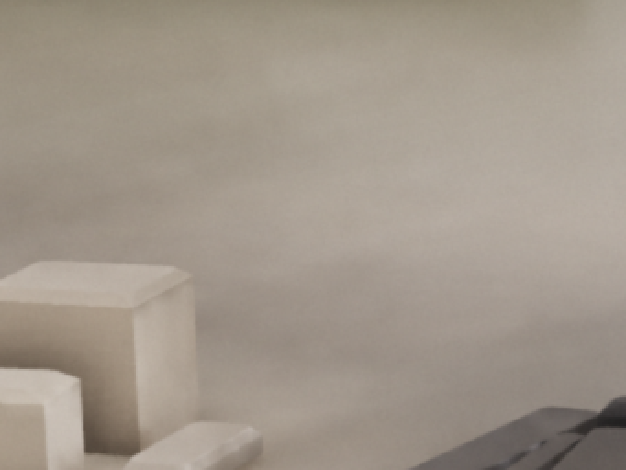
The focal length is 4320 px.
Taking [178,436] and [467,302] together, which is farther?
[467,302]

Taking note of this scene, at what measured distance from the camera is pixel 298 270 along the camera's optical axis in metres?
0.534

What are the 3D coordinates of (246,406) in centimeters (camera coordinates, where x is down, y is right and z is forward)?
(1.9, -0.7, 46.8)

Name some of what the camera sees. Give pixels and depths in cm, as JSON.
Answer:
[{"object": "medium off-white block", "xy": [19, 454], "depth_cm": 43.3}, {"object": "short flat white block", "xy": [226, 450], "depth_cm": 43.8}]

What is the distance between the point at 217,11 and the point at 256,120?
0.343ft

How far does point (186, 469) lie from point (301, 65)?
256 mm

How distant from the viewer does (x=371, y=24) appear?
0.718 m

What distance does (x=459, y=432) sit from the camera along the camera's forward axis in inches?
17.86

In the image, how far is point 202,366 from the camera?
48.7cm

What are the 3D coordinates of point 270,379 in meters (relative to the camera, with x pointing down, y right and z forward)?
(0.016, -0.005, 0.480)

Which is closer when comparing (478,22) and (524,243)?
(524,243)

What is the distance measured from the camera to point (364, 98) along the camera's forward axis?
0.650 m

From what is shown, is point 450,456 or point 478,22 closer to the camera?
point 450,456

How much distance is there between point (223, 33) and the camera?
2.345 ft

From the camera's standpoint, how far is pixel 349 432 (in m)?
0.455

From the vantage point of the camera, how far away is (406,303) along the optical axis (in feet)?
1.685

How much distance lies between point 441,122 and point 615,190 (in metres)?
0.059
